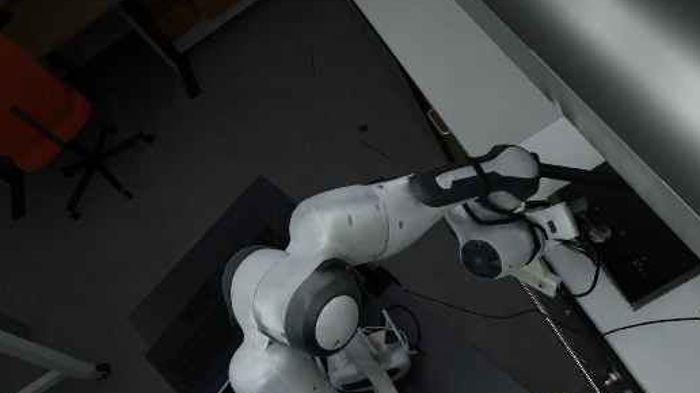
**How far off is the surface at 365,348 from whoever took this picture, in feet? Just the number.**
4.3

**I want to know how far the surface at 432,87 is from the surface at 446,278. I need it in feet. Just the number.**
3.0

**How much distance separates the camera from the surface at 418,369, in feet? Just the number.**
4.5

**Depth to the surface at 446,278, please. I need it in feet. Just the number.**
7.5

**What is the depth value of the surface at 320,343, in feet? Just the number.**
2.3

